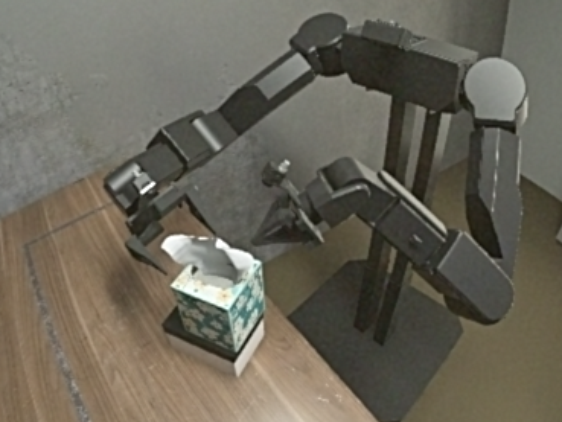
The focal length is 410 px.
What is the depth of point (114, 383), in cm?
78.6
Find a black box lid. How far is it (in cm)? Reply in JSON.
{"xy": [175, 322], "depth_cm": 77.6}
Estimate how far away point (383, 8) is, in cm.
154.5
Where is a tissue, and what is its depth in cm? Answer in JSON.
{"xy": [206, 258], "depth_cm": 68.6}
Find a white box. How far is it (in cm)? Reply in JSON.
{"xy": [206, 357], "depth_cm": 77.8}
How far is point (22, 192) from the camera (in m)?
1.24
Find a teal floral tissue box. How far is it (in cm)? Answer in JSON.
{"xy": [220, 322], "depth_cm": 66.7}
